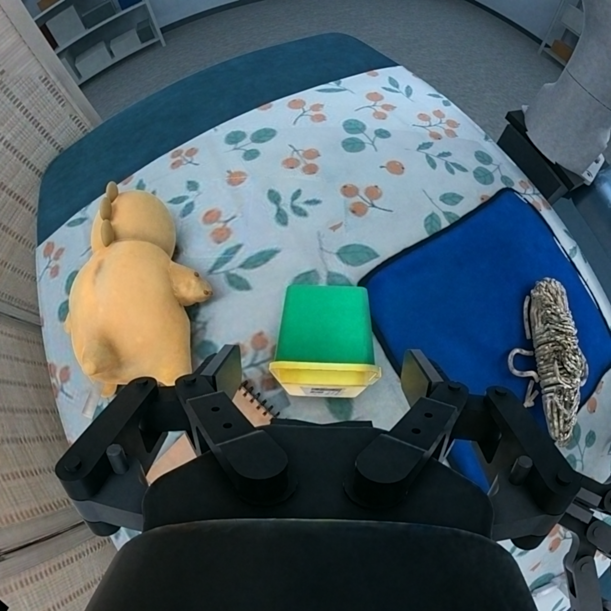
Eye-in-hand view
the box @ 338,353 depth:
7.7 in
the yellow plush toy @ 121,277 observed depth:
8.0 in
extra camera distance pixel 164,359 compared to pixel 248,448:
6.8 in
